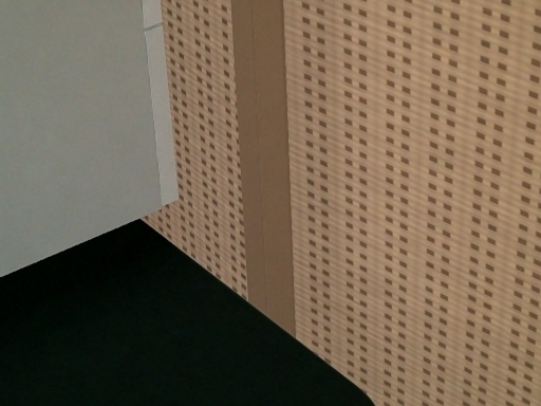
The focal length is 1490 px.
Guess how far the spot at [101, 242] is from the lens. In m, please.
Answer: About 1.24 meters.
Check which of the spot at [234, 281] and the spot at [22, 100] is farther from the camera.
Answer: The spot at [234, 281].
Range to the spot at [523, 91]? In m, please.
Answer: About 1.16 meters.
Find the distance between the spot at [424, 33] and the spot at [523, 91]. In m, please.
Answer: About 0.10 meters.
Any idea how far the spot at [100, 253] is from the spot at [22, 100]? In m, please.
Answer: About 0.18 meters.
